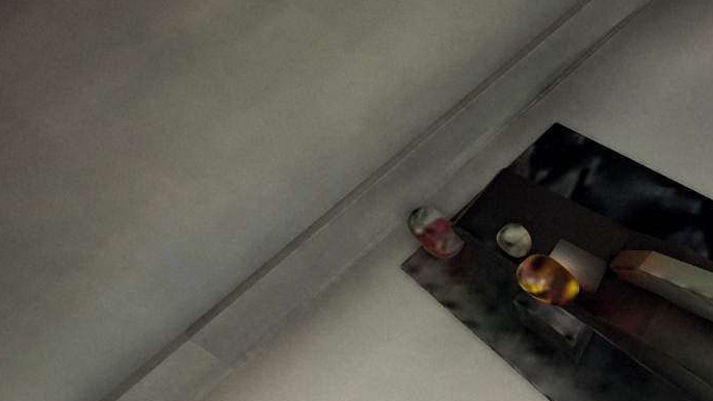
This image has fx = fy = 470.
Ranking the spot at (112, 275) and the spot at (158, 326) by distance from the camera, which comes out farther? The spot at (158, 326).
Okay, how far behind the spot at (70, 293) does the spot at (467, 272) sit? A rough figure will do. Don't use digits. Seven inches.
How far is it from the spot at (158, 326) over to the spot at (70, 293)? A rough figure will do. Don't use digits. Four inches.
I'd like the distance from the camera to the spot at (466, 64). A rough figure will do. Don't use digits. Twenty-three inches.
